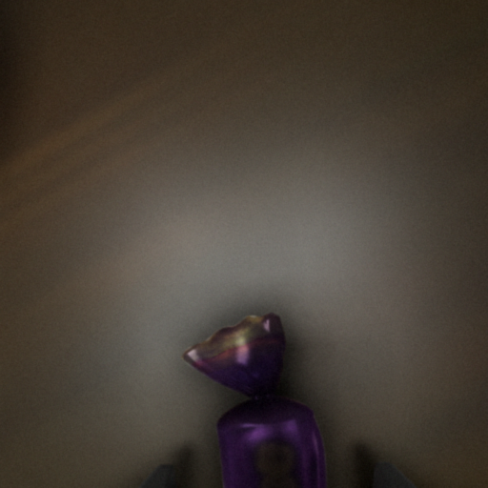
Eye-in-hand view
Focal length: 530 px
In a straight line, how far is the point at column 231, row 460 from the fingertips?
0.014m

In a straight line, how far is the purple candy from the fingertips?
0.013m

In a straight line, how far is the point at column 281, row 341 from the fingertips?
0.031m

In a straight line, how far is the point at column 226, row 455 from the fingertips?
0.016m

